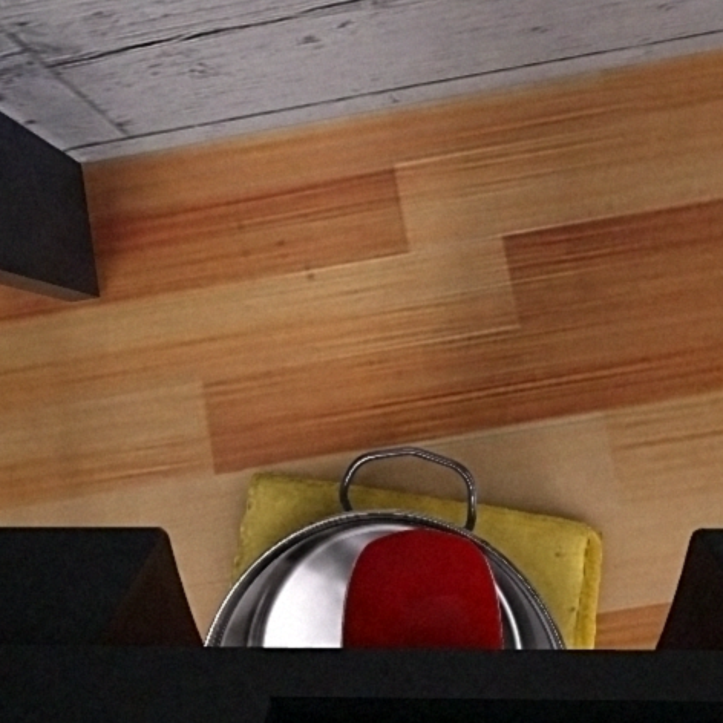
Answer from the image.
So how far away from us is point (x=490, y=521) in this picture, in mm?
Around 216 mm

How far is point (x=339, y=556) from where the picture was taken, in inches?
Around 8.6 in

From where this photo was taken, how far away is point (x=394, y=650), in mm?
Around 38 mm

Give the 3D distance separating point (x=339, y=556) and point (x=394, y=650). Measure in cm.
Around 18.6 cm

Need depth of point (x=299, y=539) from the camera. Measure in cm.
Around 19.3 cm

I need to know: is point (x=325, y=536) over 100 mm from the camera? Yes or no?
Yes

